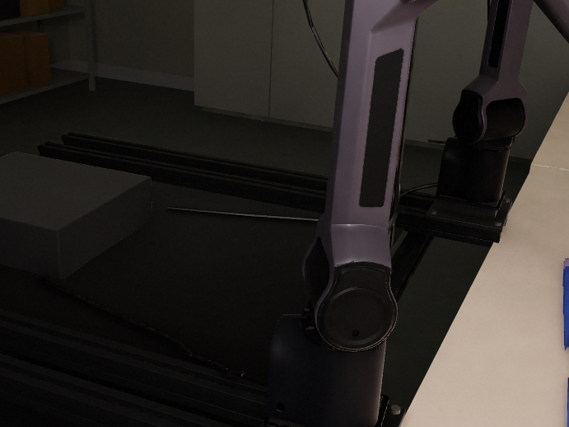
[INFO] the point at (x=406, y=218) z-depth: 46.3 inches
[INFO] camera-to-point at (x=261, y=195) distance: 49.8 inches
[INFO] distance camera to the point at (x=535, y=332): 35.5 inches
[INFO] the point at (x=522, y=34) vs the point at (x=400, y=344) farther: the point at (x=400, y=344)
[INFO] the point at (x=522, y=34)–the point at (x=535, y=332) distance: 16.6 inches
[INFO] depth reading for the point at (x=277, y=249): 42.8 inches
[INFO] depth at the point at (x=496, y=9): 41.6 inches
